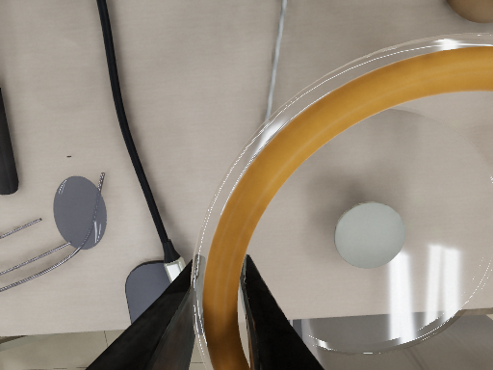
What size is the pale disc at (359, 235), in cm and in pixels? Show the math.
Physical size ≈ 3.7 cm
Edges: (334, 235), (405, 235)
Size in the image = 405 - 334 = 71 px
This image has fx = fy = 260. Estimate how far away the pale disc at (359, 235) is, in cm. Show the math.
Depth = focal length * physical size / size in the image = 260 * 3.7 / 71 = 13.5 cm
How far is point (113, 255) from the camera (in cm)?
16.7
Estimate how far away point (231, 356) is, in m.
0.08
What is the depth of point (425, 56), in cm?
6.6
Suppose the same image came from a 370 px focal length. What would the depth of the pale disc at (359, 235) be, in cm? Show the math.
Depth = focal length * physical size / size in the image = 370 * 3.7 / 71 = 19.3 cm
